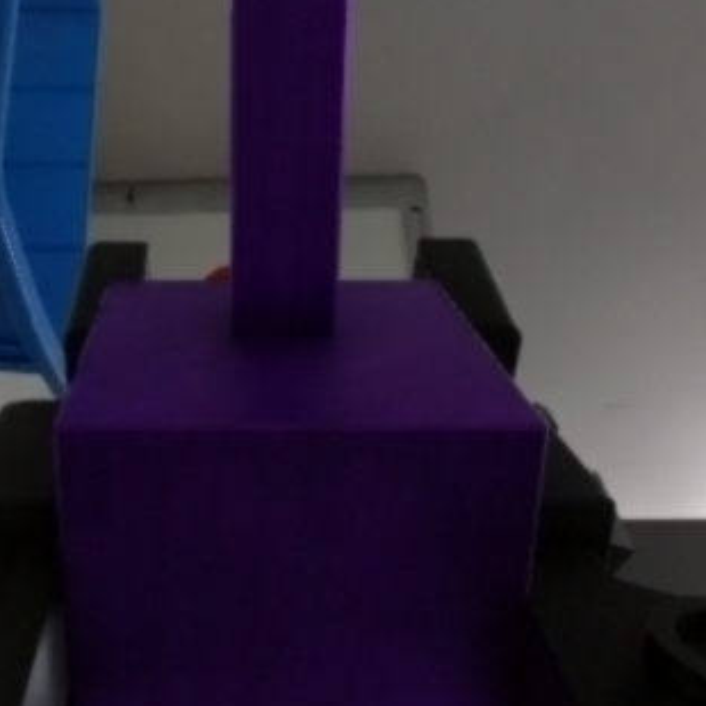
closer one (the spot at pixel column 600, row 306, the spot at pixel column 103, row 306)	the spot at pixel column 103, row 306
the purple block at column 290, row 509 depth	0.057 meters
lens-to-spot at pixel column 301, row 69 distance	0.062 meters
nearer to lens (the spot at pixel column 554, row 645 / the spot at pixel column 659, row 48)	the spot at pixel column 554, row 645
viewer distance to the spot at pixel column 625, row 7	0.802 meters
the spot at pixel column 534, row 611 camera distance	0.061 meters
